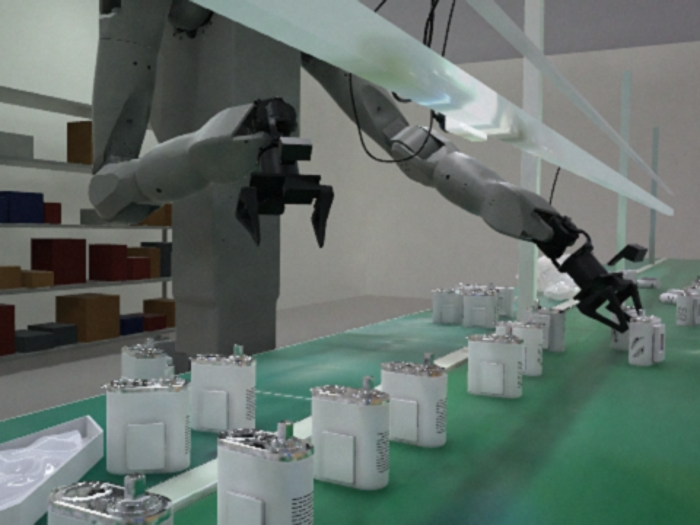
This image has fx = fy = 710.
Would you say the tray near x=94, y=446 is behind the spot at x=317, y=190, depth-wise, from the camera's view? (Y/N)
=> N
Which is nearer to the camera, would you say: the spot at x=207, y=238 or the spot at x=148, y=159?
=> spot at x=148, y=159
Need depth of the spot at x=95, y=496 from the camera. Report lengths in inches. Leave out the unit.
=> 14.8
